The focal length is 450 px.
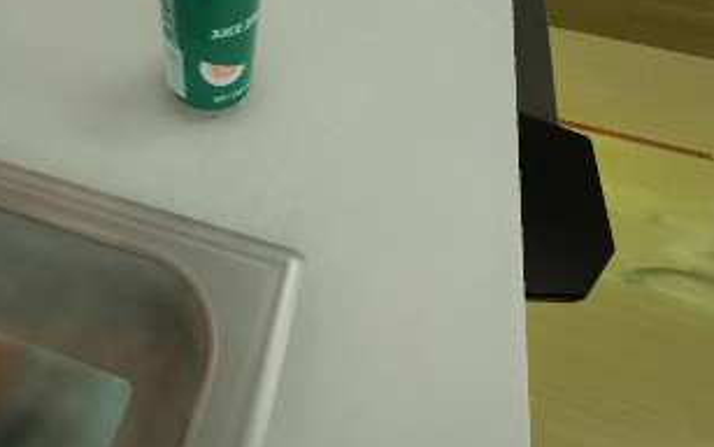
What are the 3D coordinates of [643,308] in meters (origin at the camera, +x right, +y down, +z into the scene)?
(0.614, 0.185, 1.396)

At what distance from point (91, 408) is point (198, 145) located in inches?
7.60

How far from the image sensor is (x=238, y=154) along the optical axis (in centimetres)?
26.2

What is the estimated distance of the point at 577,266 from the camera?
328mm

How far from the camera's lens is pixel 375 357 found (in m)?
0.23

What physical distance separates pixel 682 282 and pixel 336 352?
144.7 cm

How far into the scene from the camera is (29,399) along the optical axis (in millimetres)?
260

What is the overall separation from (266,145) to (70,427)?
0.744ft

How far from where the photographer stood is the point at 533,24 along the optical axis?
459 mm

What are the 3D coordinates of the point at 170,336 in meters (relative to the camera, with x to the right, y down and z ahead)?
(-0.134, 0.079, 0.294)

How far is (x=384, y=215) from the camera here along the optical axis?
0.892 feet

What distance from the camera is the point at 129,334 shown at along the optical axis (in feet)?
0.96

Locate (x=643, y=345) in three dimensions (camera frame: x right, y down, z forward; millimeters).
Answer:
(587, 263, 1345)

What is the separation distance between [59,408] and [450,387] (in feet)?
0.80

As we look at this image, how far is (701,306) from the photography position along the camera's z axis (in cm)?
144.6

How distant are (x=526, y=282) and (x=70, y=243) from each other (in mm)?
268

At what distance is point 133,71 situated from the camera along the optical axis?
26.8 centimetres

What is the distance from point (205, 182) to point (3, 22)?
0.705 feet
